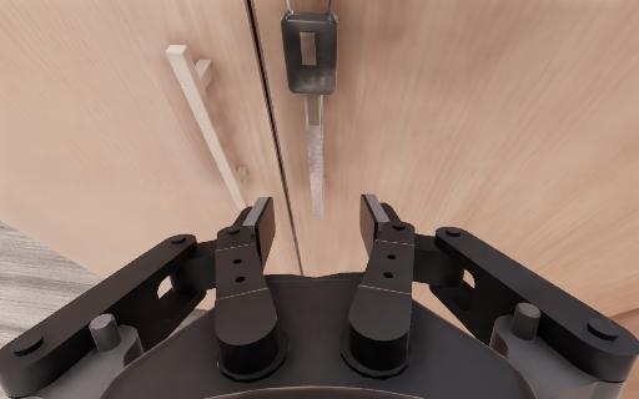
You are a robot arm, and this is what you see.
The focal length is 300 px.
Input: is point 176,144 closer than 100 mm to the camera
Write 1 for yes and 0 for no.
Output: 0
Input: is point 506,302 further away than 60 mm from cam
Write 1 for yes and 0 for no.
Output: 1
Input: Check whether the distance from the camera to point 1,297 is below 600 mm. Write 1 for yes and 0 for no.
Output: 0
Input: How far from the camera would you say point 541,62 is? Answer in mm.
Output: 150
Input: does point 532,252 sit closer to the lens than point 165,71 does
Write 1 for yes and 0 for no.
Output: 0
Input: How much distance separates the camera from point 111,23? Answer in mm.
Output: 163
